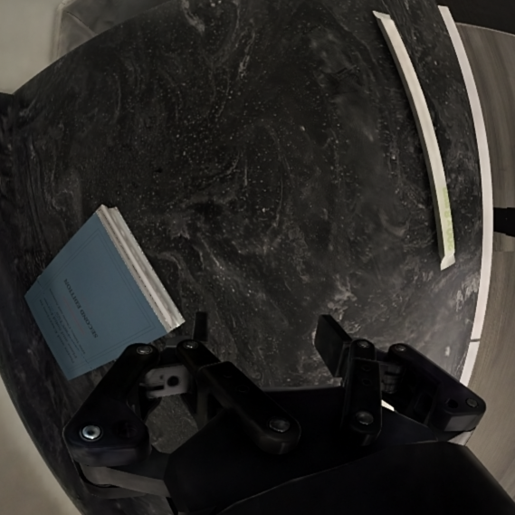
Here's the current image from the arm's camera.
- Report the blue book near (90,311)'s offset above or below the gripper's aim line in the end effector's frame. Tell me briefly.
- Move 57 mm down.
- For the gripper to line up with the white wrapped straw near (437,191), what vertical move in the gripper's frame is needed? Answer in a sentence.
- To bring the jaws onto the white wrapped straw near (437,191) vertically in the wrist view, the gripper should travel 90 mm up.
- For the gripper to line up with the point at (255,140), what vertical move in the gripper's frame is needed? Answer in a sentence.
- To bring the jaws onto the point at (255,140) vertically in the wrist view, the gripper should travel 127 mm up.
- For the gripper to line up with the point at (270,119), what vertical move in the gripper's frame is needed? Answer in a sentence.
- To bring the jaws onto the point at (270,119) vertically in the wrist view, the gripper should travel 147 mm up.
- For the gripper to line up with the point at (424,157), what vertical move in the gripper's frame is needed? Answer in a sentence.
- To bring the jaws onto the point at (424,157) vertically in the wrist view, the gripper should travel 119 mm up.
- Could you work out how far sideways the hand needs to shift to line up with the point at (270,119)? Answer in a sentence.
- The horizontal offset in the image from the tool tip to the point at (270,119) is 22 mm to the right.
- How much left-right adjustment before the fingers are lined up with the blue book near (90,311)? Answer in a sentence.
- Laterally, the blue book lies away from the gripper tips by 180 mm to the left.
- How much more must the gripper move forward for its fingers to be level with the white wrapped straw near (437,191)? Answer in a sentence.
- The gripper's remaining advance to be level with the white wrapped straw near (437,191) is 34 mm.
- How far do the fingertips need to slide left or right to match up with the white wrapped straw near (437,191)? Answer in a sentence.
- To be in line with the white wrapped straw near (437,191), the fingertips should slide 155 mm to the right.
